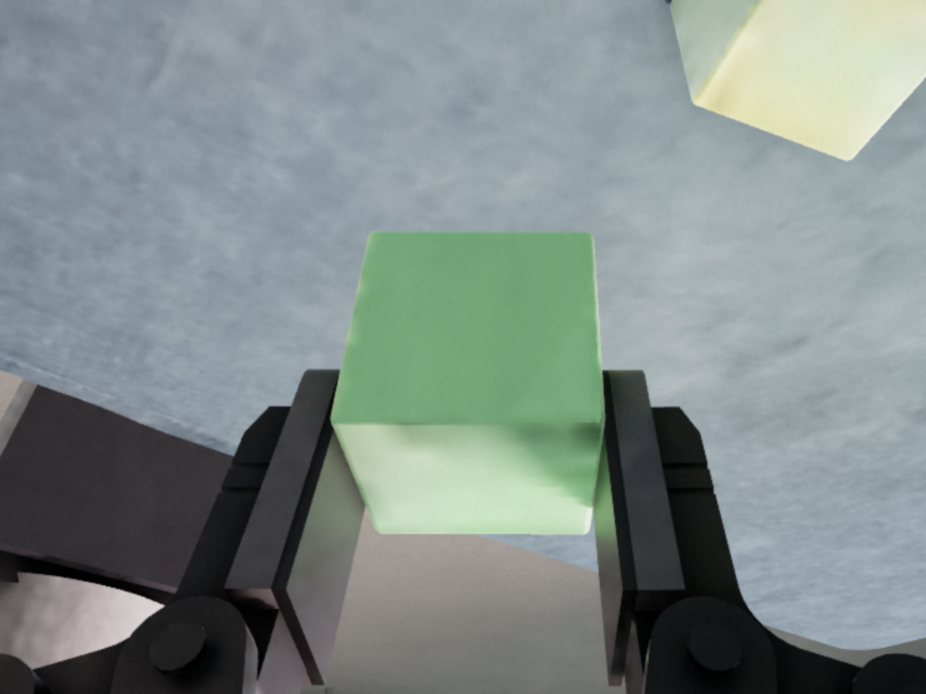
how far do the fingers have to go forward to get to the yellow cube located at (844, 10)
0.047 m
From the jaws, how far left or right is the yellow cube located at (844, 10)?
right 0.056 m
